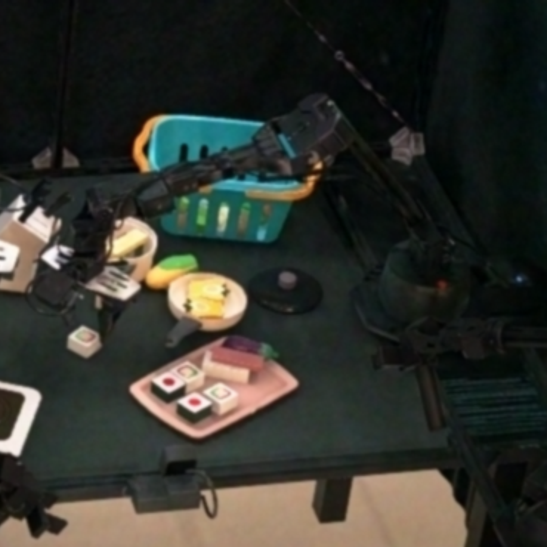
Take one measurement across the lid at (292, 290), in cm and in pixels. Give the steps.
Physical span ≈ 11.5 cm
Endpoints: (248, 290), (323, 290)
Span in the image = 323 − 248 = 75 px
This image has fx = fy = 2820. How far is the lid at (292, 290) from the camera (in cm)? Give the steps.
Depth = focal length × physical span / span in the image = 2820 × 11.5 / 75 = 432.4 cm
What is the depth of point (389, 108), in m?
4.59
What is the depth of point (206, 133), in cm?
442.4
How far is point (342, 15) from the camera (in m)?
4.45
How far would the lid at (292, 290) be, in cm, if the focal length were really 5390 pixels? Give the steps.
Depth = focal length × physical span / span in the image = 5390 × 11.5 / 75 = 826.5 cm
